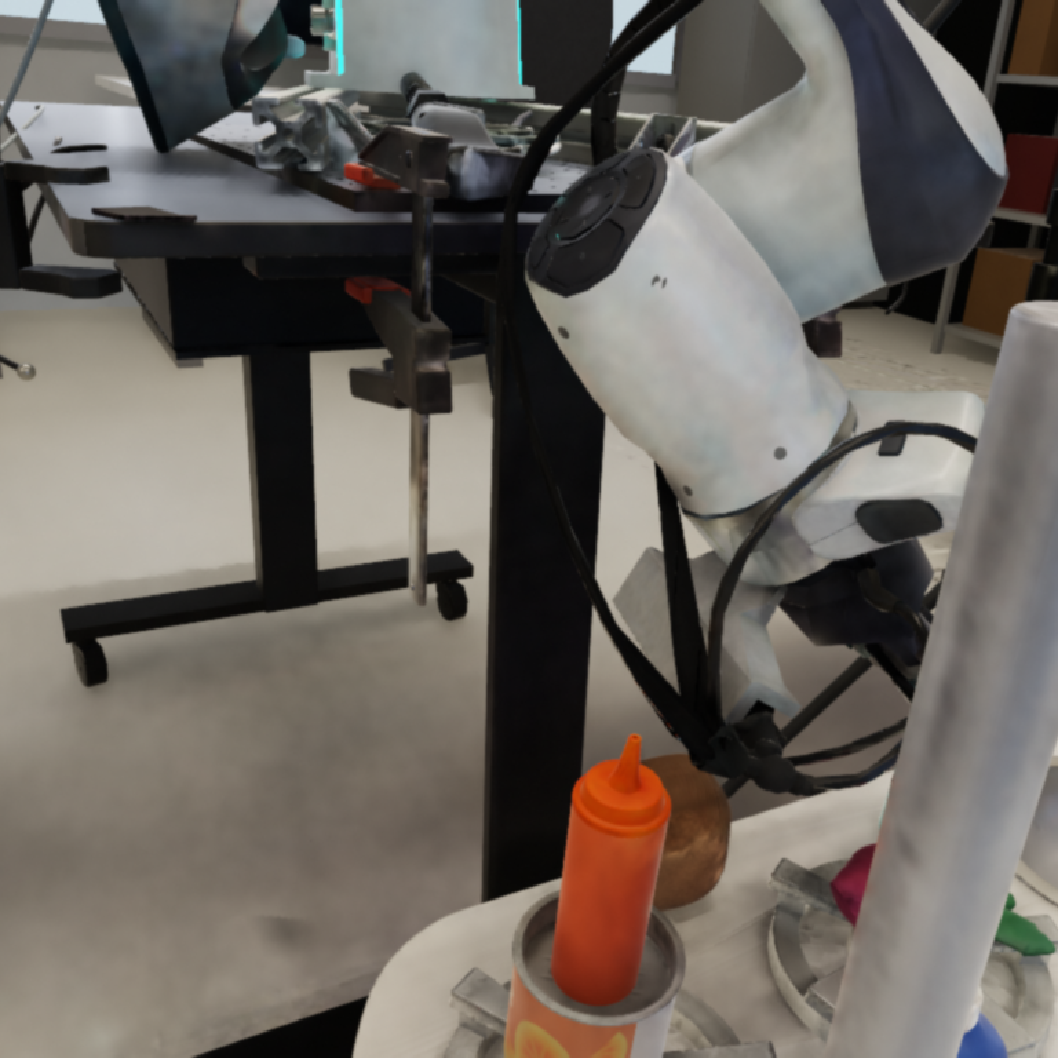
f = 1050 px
Question: Tell me the width of the orange bottle near (620,878) in the real world. (Unit: millimeters) Just the number.
Answer: 33

Question: Please report the distance between the lens and the orange bottle near (620,878). (Unit: millimeters) Just the number.
Answer: 361

